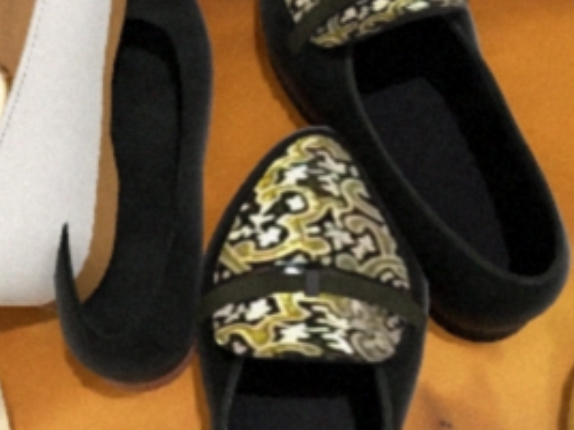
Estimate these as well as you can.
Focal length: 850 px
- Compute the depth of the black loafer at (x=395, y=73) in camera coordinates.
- Around 39.4 cm
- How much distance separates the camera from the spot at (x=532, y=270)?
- Around 34.4 cm
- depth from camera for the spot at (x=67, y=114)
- Around 33.0 cm
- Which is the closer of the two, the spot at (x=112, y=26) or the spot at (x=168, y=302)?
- The spot at (x=168, y=302)
